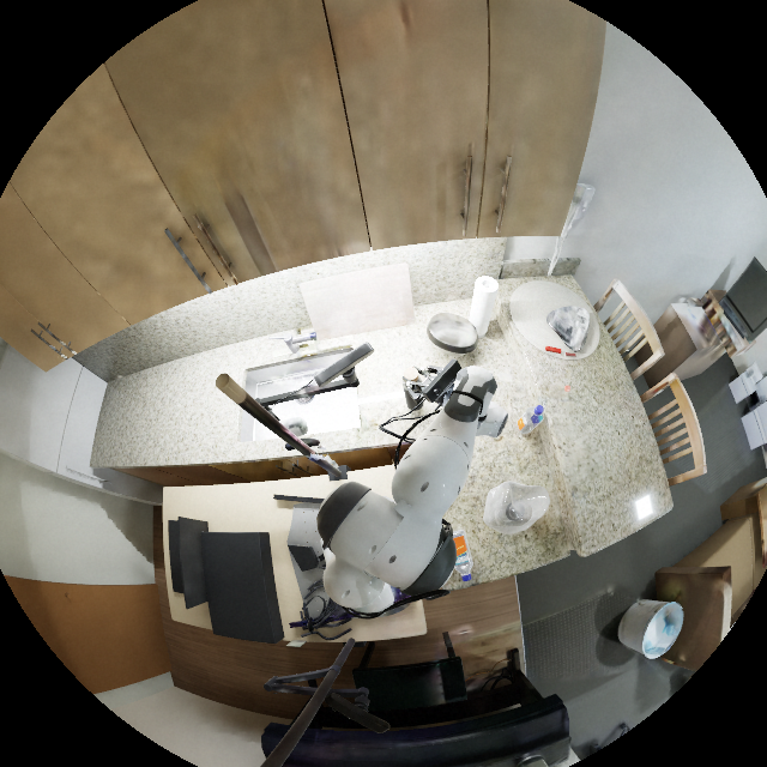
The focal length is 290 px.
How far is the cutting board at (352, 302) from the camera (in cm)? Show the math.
Real size ≈ 45.9 cm
Opposite edges: (308, 311), (412, 292)
Size in pixels = √((412 - 308)² + (311 - 292)²) = 106 px
Depth = focal length · real size / size in pixels = 290 · 45.9 / 106 = 125.6 cm
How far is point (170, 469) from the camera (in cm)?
129.6
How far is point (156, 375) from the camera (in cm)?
141.6
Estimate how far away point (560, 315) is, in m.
1.088
